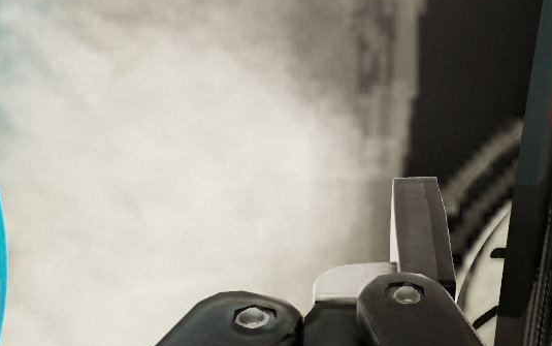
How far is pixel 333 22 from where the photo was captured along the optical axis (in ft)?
0.588

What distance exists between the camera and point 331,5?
178 mm

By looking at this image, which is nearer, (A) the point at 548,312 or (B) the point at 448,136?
(A) the point at 548,312

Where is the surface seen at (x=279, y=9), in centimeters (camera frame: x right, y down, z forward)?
(0.1, -2.8, 17.6)

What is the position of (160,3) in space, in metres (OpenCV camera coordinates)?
(-0.019, -0.028, 0.172)

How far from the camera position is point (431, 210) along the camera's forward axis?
0.151 metres

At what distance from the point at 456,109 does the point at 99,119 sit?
67 mm

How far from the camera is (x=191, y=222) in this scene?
7.46 inches

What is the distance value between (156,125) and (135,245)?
0.024m

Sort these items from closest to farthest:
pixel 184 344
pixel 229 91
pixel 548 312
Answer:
pixel 184 344, pixel 548 312, pixel 229 91

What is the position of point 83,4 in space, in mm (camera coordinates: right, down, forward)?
(-31, -28, 169)

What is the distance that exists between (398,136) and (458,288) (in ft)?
0.134

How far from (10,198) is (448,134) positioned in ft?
0.268

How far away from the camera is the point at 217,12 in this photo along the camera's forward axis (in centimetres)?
17.4

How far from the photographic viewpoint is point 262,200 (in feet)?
0.626

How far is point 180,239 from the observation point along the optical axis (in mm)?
190

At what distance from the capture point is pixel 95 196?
183 mm

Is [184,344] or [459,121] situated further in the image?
[459,121]

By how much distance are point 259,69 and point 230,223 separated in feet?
0.100

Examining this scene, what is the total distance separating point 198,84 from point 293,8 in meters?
0.021

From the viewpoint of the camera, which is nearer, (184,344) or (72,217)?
(184,344)

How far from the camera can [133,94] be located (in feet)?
0.581

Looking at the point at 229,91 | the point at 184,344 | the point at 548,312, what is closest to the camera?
the point at 184,344
